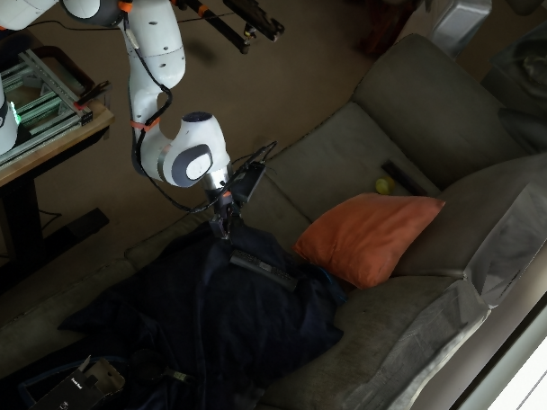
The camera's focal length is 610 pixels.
distance the remote control at (247, 263) and the long dark box at (79, 390)

Estimated: 51 cm.

The orange pillow at (347, 237): how much farther than point (308, 398)?

It's 37 cm deeper.

From this vantage point, how far off is the remote control at (247, 263)?

Its depth is about 158 cm.

Which is at a greater distance from the camera, the long dark box at (79, 390) or point (478, 155)?

Probably point (478, 155).

Identify whichever of point (150, 190) and point (279, 347) lies farther from the camera.

Point (150, 190), I'd say.

Distance of point (324, 387) from the lens?

Close to 139 cm.

